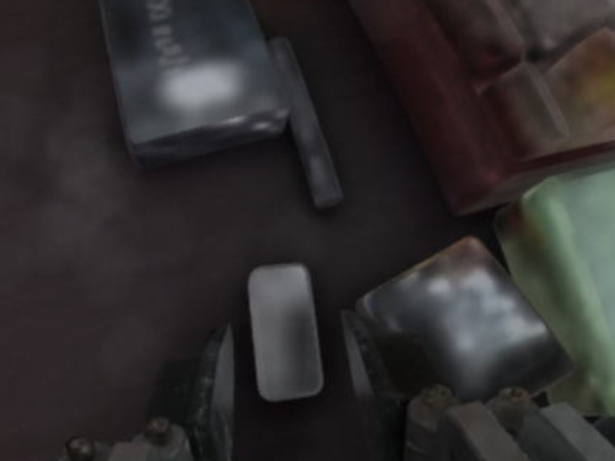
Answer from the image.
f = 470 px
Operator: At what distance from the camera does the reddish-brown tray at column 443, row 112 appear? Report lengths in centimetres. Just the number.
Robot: 16.3
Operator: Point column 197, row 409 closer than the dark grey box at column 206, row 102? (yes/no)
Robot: yes
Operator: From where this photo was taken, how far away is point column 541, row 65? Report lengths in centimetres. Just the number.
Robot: 15.9
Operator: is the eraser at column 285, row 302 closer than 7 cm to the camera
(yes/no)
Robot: no
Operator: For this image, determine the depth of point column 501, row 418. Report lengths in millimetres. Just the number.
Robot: 68
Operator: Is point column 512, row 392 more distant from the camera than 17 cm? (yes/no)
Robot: no
